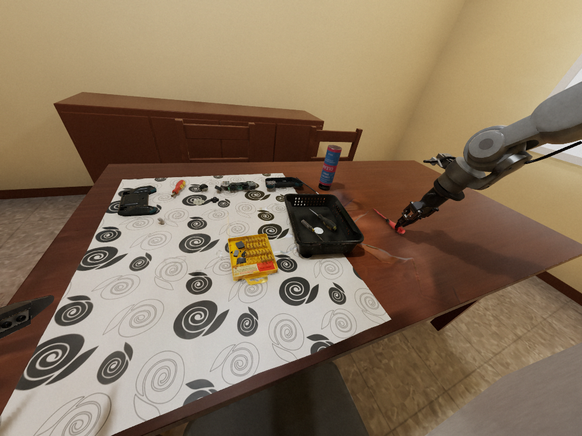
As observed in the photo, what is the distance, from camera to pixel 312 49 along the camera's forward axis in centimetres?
181.8

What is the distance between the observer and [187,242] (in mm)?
524

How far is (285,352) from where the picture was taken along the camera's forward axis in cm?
35.4

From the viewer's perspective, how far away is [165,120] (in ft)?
4.476

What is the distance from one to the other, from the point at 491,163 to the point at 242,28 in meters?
1.961

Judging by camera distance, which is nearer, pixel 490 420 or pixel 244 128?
pixel 490 420

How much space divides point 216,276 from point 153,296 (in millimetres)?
121

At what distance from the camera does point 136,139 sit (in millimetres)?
1373

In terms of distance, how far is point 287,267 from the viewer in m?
0.503

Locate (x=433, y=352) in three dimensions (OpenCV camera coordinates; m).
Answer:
(0.823, 0.778, 1.156)

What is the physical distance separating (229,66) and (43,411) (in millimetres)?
2091

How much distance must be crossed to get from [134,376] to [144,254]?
0.257 meters

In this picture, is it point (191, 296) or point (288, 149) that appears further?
point (288, 149)

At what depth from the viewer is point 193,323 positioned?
371 millimetres

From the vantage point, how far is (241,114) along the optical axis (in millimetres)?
1568

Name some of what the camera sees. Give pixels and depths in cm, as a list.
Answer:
- spray can (327, 177): 81.4 cm
- yellow bit case (258, 259): 50.6 cm
- chair (327, 134): 130.9 cm
- black controller back shell (133, 200): 60.9 cm
- black plastic basket (329, 246): 53.5 cm

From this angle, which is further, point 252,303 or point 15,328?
point 252,303

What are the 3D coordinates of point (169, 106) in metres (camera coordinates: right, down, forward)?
(-0.882, -0.812, 1.458)
